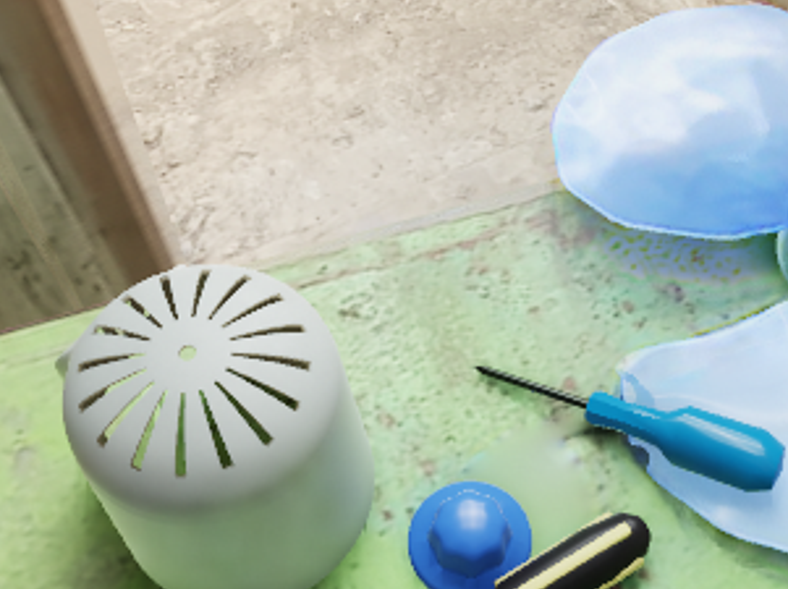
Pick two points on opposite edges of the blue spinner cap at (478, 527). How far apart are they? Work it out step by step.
Physical span ≈ 5.5 cm
Edge pixels: (422, 583), (510, 496)
Span in the image = √((510 - 422)² + (583 - 496)²) = 124 px
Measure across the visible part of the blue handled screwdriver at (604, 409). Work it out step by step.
Physical span ≈ 15.2 cm
Edge pixels: (474, 366), (782, 469)
Span in the image = √((782 - 474)² + (469 - 366)²) = 325 px
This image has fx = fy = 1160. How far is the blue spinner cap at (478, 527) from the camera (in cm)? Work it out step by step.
Distance from the camera = focal length · physical span / span in the image = 1160 · 5.5 / 124 = 51.5 cm
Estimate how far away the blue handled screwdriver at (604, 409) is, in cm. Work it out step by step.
Distance from the camera = focal length · physical span / span in the image = 1160 · 15.2 / 325 = 54.3 cm
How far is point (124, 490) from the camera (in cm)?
41.8
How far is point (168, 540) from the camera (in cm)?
44.1
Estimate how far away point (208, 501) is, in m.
0.416
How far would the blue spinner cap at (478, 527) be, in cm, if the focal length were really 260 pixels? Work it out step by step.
Distance from the camera = focal length · physical span / span in the image = 260 · 5.5 / 124 = 11.5 cm
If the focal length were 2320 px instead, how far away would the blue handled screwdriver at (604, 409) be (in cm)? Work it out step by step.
Distance from the camera = focal length · physical span / span in the image = 2320 · 15.2 / 325 = 108.5 cm
